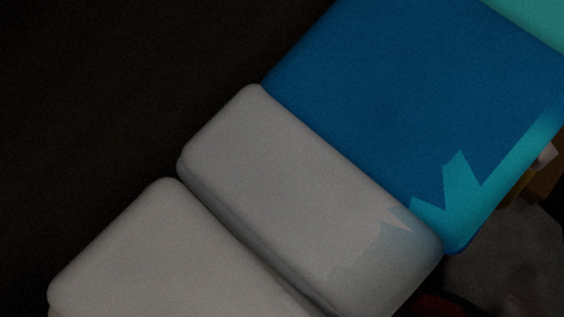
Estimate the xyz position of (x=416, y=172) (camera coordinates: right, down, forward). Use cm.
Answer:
(9.7, 1.0, 35.7)

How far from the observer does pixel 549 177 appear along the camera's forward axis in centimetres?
89.0

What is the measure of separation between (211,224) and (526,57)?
0.262 metres

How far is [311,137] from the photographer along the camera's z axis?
0.375 m

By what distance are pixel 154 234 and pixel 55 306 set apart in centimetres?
8.3

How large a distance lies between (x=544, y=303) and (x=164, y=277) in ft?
2.775

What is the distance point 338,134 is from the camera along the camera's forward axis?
372 millimetres

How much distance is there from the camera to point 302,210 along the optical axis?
0.358 metres

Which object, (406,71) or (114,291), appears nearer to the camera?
(114,291)

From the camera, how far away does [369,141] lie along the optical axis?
367 millimetres

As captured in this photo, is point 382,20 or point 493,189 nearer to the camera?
point 493,189

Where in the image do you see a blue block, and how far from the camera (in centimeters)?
[443, 109], 36.7 centimeters

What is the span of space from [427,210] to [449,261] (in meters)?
0.607

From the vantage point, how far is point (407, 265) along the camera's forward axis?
0.340 m

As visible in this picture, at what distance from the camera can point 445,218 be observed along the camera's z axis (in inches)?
13.67

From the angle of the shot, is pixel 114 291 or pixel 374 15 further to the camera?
pixel 374 15

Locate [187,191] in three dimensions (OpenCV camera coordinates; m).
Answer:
(-0.069, 0.024, 0.365)

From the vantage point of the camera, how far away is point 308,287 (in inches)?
14.46
